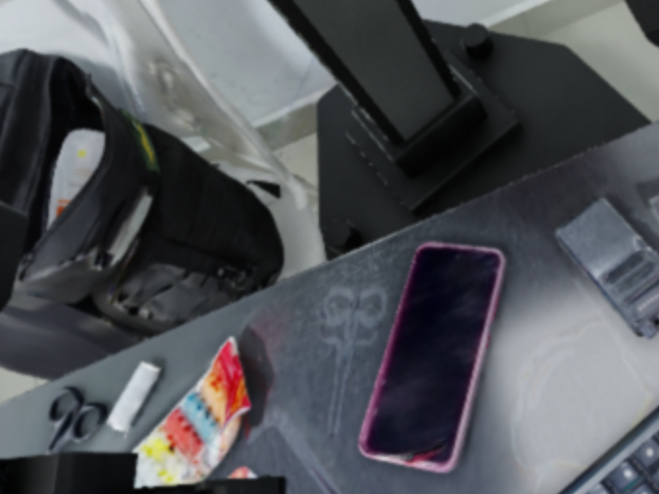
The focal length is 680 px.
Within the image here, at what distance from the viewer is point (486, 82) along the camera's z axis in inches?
47.28

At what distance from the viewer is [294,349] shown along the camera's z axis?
632 mm

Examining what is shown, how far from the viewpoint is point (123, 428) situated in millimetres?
673

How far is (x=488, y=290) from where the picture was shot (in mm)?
550

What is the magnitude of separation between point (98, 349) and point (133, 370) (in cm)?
26.3

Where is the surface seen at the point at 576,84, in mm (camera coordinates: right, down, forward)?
(444, -289, 1117)

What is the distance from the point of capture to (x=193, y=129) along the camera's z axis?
1.17m

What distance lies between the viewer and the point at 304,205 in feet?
3.67

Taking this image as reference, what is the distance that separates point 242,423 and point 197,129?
647 mm

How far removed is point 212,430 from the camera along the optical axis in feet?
2.03

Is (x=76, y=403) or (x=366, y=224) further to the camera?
(x=366, y=224)

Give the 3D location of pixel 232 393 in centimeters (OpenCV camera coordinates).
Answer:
(-6.4, 11.7, 61.5)

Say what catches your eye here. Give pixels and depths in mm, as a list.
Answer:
- phone (450,304): 563 mm

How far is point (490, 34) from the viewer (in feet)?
4.03

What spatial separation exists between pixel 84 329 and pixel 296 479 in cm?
40.8

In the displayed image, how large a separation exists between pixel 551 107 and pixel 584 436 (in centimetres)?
76.9
